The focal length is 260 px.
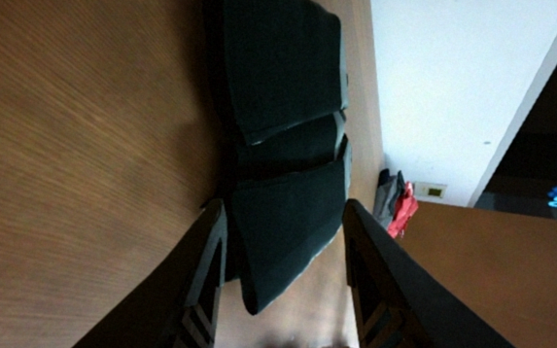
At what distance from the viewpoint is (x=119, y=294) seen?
0.152 meters

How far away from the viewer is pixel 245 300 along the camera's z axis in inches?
8.86

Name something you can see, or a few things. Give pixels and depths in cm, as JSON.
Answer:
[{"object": "black cloth", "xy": [302, 190], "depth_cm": 23.7}, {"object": "grey folded garment", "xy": [382, 217], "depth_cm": 99.9}, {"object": "dark grey garment", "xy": [400, 179], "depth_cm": 107.1}]

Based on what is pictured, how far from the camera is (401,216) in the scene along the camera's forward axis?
1036 mm

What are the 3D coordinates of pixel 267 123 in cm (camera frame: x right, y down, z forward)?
(-0.8, -3.7, 19.3)

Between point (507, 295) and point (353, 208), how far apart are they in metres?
1.455

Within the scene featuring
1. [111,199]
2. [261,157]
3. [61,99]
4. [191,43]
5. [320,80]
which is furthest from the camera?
[320,80]

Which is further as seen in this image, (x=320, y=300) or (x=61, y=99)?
(x=320, y=300)

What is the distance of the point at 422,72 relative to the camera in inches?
28.72

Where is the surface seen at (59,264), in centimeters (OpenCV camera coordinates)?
(-10.3, 4.3, 12.4)

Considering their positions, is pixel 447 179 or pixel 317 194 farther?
pixel 447 179

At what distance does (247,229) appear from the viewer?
0.623 feet

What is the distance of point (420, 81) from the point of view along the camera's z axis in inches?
29.76

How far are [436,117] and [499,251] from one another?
2.533ft

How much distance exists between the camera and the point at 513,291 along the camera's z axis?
3.597ft

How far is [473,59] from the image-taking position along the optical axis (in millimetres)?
654

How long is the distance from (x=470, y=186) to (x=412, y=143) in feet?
1.240

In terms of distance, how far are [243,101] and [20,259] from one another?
135mm
